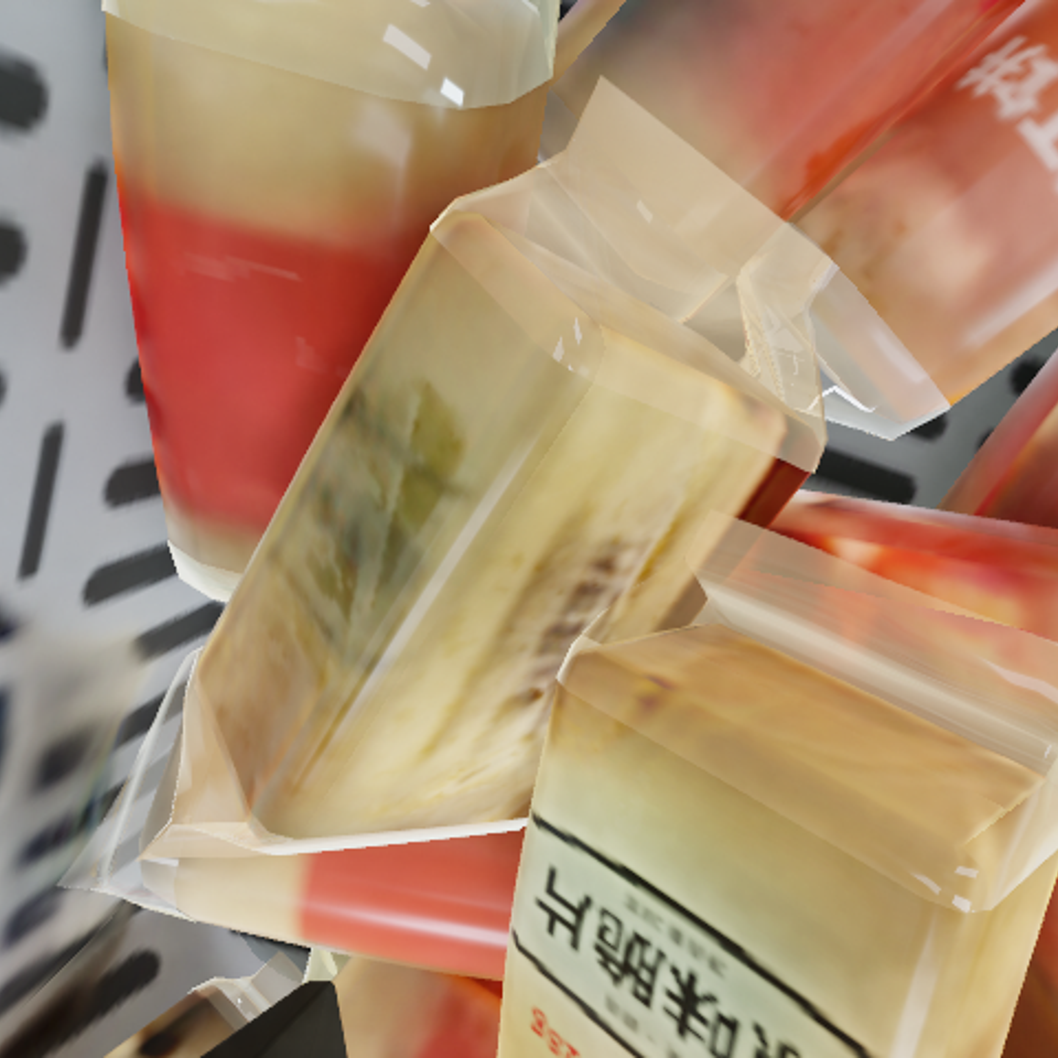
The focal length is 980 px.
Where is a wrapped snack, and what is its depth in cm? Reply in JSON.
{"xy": [834, 818], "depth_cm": 8.7}
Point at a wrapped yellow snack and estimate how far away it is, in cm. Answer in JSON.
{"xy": [560, 479], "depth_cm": 9.1}
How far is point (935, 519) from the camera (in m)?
0.122
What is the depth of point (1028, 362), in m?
0.155
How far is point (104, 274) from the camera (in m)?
0.106
